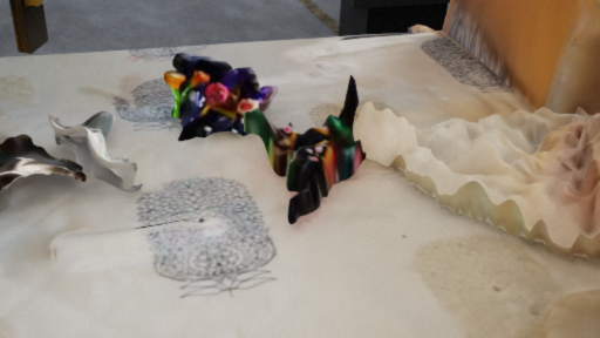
Input: What's the range from the camera to the point at x=33, y=149? A rough figure will do. Answer in a sentence.
Output: The range from the camera to the point at x=33, y=149 is 22 inches.
Input: What's the range from the camera to the small wavy off-white sheet at x=83, y=144? A rough figure will do. Answer in a sentence.
Output: The range from the camera to the small wavy off-white sheet at x=83, y=144 is 22 inches.
Input: What's the range from the camera to the large rippled cream sheet at x=547, y=182? A rough figure will do. Answer in a sentence.
Output: The range from the camera to the large rippled cream sheet at x=547, y=182 is 20 inches.
Input: What's the range from the camera to the crumpled dark fragment at x=22, y=147? A rough figure will do. Answer in a sentence.
Output: The range from the camera to the crumpled dark fragment at x=22, y=147 is 22 inches.
Input: What's the range from the camera to the point at x=441, y=26? A rough figure will do. Answer in a sentence.
Output: The range from the camera to the point at x=441, y=26 is 40 inches.
Input: What's the range from the camera to the point at x=588, y=159? A rough figure will do. Answer in a sentence.
Output: The range from the camera to the point at x=588, y=159 is 21 inches.
Input: How far is the large rippled cream sheet at x=547, y=182 away from the small wavy off-white sheet at x=83, y=144? A rough figure will do. Answer in a sentence.
Output: distance from the large rippled cream sheet at x=547, y=182 to the small wavy off-white sheet at x=83, y=144 is roughly 14 inches
Input: Quick sanity check: the point at x=527, y=5 more than 60 inches out from the camera?
Output: no
